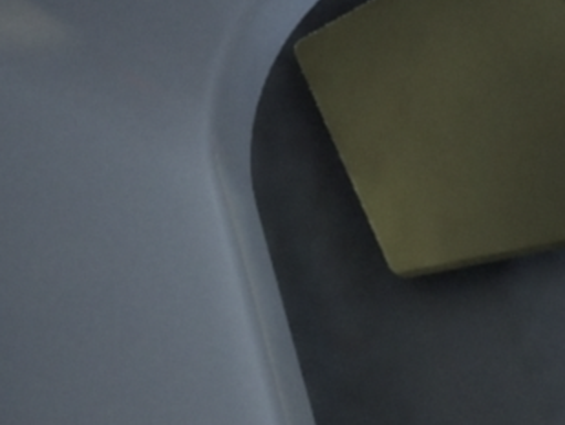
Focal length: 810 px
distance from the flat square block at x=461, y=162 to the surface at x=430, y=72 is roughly 0.012 m
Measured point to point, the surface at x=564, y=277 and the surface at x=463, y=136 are 0.020 m apart.
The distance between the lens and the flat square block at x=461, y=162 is 0.097 m.
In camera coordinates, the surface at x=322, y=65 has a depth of 0.109 m.
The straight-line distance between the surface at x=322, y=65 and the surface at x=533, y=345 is 0.045 m.
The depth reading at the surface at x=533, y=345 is 0.093 m.
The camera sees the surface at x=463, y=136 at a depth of 0.097 m.
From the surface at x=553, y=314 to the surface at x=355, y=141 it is 0.032 m.
